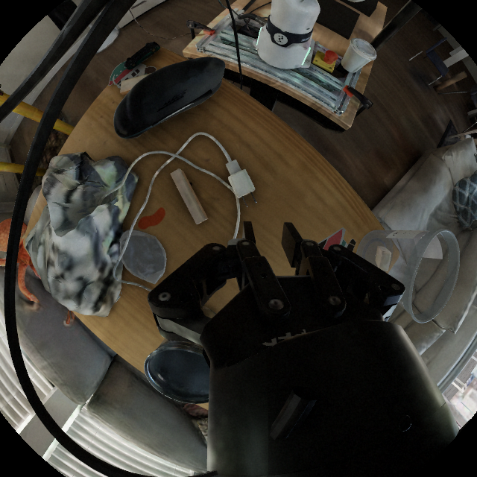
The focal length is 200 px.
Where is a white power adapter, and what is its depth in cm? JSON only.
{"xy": [241, 177], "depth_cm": 24.2}
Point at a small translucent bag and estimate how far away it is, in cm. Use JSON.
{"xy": [147, 267], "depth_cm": 26.8}
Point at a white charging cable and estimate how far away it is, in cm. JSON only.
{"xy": [233, 167], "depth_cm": 24.4}
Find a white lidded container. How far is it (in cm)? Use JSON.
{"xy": [353, 63], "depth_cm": 38.4}
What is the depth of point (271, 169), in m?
0.266
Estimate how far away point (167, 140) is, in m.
0.257
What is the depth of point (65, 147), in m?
0.249
